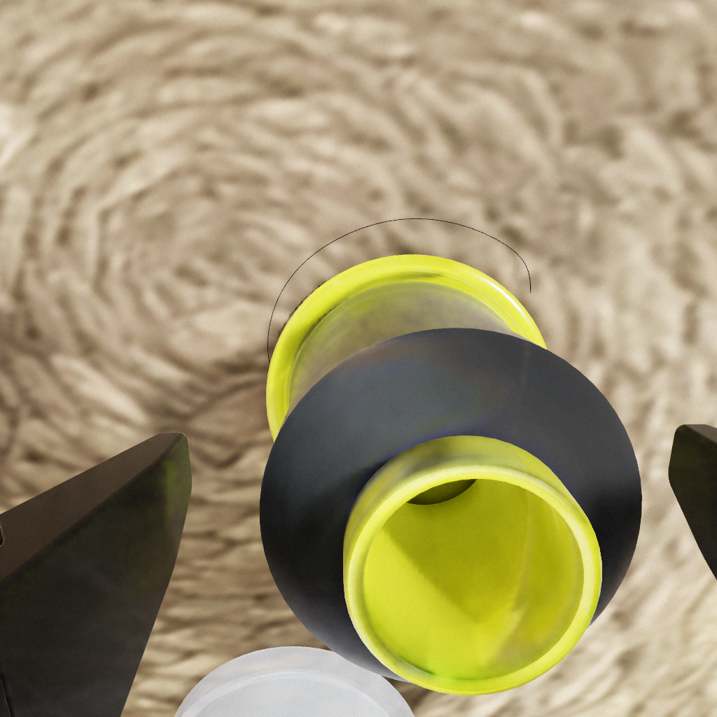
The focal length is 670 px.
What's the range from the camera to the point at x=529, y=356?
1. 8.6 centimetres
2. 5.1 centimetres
1.

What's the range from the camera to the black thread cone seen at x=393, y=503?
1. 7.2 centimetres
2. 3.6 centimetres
1.

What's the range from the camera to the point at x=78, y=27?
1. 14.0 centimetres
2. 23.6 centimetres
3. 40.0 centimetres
1.

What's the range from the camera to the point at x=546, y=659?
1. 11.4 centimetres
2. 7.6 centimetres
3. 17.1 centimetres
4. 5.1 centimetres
2.

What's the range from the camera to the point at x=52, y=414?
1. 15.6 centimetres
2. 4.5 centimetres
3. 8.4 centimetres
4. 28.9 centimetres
1.

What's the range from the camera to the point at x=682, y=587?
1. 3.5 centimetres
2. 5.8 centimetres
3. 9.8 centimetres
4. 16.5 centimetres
4.

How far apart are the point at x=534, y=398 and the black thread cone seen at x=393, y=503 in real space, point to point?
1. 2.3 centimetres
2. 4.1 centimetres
1.

